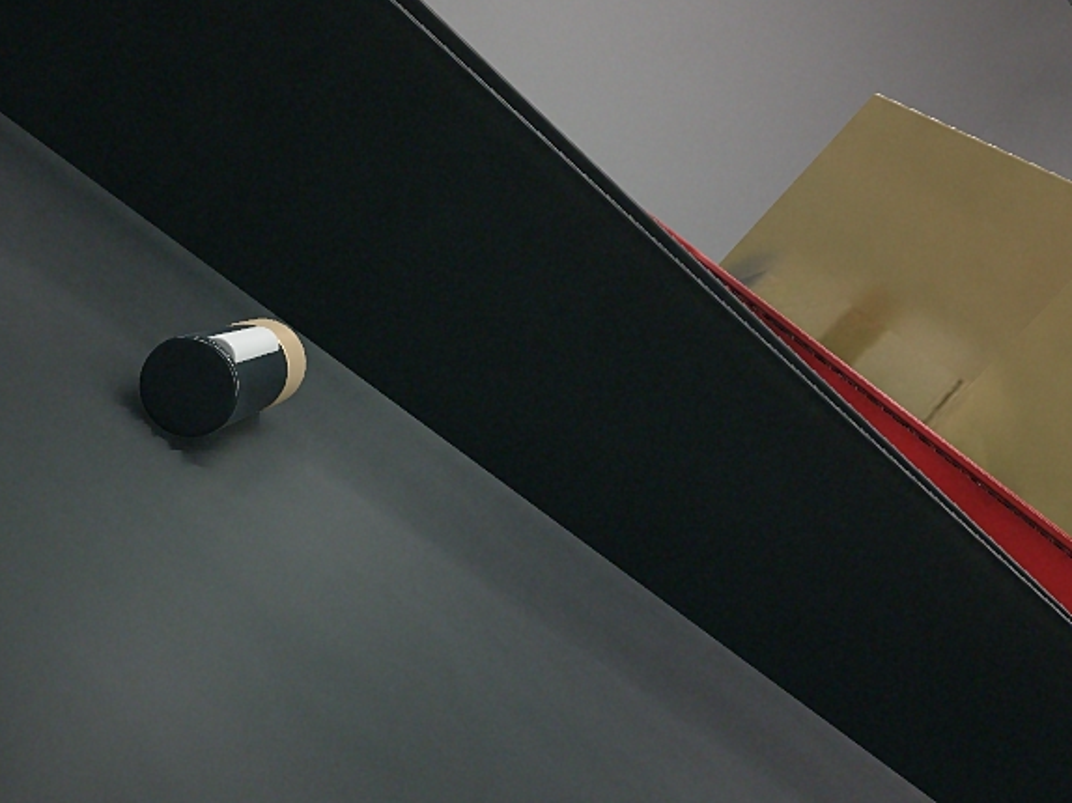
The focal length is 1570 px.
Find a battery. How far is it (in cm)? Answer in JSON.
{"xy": [178, 389], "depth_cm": 21.2}
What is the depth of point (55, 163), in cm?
31.4
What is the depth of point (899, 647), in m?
0.456
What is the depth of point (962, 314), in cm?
119.2
